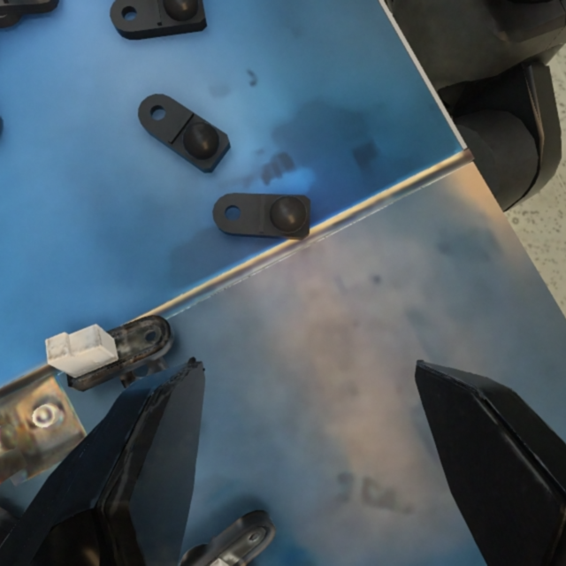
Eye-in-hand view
[request] Please say if the spot at (419, 44) is on the left or right of the tool.
[reply] right
[request] I need to point straight at the black housing at pixel (284, 223). How much left/right, how much up/down?
[reply] Go 6 mm to the left and 29 mm up.
[request] Teleop check — nudging the hand 40 mm forward, would it still be short of the black housing at pixel (284, 223)? (Y/N)
[reply] Y
[request] Tell me the up/down offset of the spot at (419, 44) relative to the end effector's line of sight in the wrist image.
[reply] Roughly 138 mm up.
[request] gripper pushed 180 mm where it points... still short of the spot at (419, 44)? (Y/N)
[reply] Y
